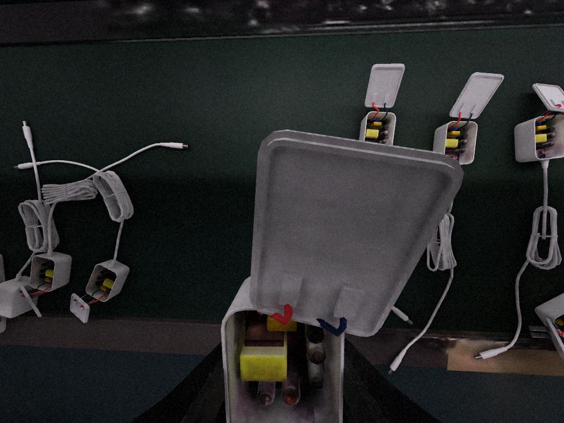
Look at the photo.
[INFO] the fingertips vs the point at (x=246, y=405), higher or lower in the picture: higher
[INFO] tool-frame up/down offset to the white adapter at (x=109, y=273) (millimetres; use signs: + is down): 91
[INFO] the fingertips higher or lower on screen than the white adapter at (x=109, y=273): lower
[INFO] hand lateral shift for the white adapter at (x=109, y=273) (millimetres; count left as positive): 256
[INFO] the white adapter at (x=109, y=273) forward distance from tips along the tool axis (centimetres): 20.7
